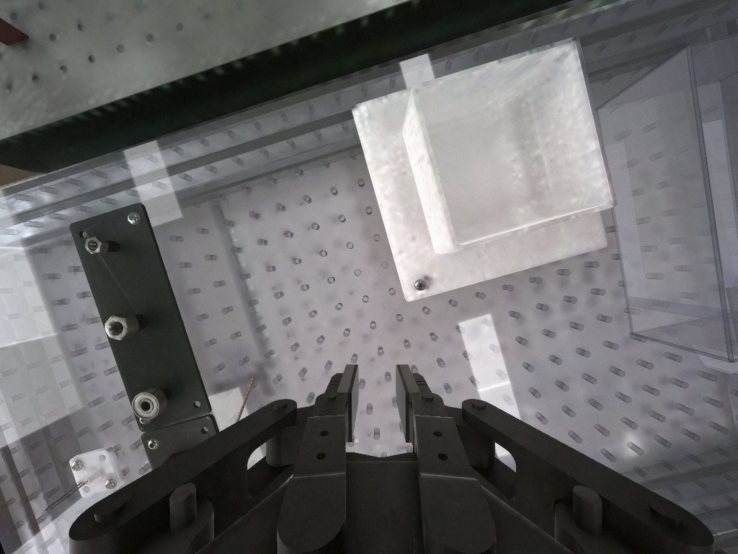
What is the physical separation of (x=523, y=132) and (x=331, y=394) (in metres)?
0.24

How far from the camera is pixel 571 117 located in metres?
0.17

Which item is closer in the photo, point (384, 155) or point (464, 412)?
point (464, 412)

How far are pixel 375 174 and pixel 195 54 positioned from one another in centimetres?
16.6

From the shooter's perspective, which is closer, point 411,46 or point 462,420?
point 462,420

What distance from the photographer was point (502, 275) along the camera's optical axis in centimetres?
21.6

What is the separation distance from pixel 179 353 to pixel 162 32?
26.1 centimetres

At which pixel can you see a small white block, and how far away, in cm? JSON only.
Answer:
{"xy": [96, 472], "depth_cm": 23.2}

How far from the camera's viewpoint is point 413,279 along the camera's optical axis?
218 millimetres

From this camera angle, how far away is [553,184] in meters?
0.20

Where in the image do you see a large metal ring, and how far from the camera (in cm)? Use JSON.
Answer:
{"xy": [141, 402], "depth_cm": 21.1}

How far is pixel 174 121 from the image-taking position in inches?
9.40

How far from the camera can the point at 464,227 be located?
0.21 m

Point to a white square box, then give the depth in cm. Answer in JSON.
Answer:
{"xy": [481, 181], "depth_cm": 21.0}

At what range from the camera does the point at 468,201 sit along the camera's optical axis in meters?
0.21

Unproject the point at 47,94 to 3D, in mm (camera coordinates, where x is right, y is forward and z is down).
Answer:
(-259, 202, -146)

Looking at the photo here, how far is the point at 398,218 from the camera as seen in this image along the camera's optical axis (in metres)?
0.21

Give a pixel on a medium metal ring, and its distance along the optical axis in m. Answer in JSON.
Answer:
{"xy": [119, 335], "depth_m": 0.206}

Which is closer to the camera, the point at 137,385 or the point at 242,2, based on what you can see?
the point at 242,2

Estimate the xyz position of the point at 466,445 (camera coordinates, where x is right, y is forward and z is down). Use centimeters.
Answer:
(3.6, 9.2, 6.1)

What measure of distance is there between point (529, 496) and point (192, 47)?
327 mm
